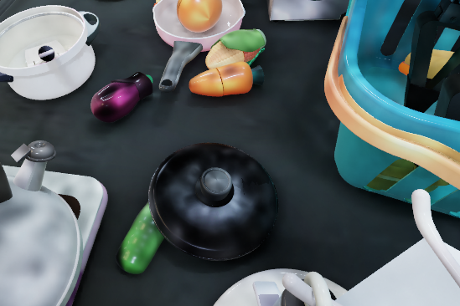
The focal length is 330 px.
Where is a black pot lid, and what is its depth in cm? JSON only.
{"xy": [223, 191], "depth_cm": 26.3}
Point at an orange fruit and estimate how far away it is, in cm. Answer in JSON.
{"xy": [191, 3], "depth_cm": 39.0}
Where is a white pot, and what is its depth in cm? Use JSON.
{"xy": [7, 63], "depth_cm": 40.3}
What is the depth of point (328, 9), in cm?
41.5
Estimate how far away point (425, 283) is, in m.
0.07
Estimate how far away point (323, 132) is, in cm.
32.9
